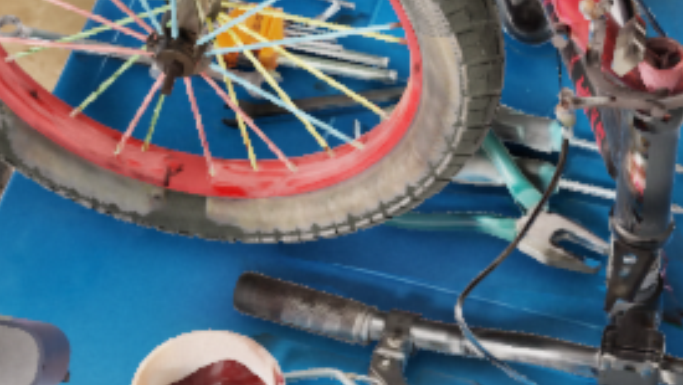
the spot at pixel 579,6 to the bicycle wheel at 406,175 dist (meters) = 0.29
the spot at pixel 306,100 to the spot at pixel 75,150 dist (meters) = 0.21
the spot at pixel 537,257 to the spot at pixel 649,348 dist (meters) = 0.13
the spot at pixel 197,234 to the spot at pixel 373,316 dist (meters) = 0.15
